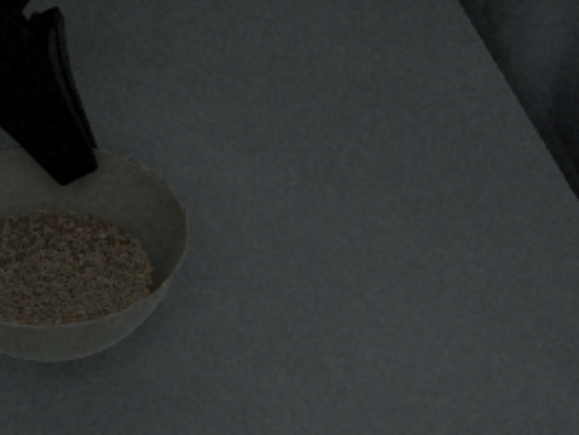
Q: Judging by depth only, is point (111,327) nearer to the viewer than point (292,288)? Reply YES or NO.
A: YES
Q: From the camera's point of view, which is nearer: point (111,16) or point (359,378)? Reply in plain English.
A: For point (111,16) versus point (359,378), closer to the camera is point (359,378).
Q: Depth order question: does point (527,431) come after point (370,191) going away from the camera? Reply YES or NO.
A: NO
